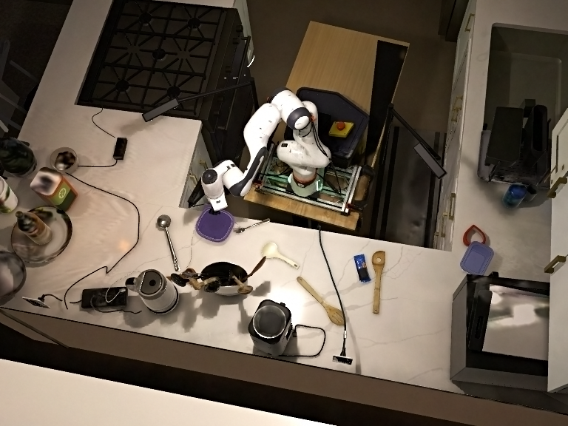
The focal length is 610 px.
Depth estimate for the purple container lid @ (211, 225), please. 2.90 meters
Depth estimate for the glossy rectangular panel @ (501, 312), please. 2.36 meters
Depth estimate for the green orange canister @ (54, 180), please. 2.87 meters
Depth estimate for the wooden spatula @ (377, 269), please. 2.82 meters
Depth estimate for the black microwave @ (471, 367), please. 2.30 meters
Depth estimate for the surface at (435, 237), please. 3.56 meters
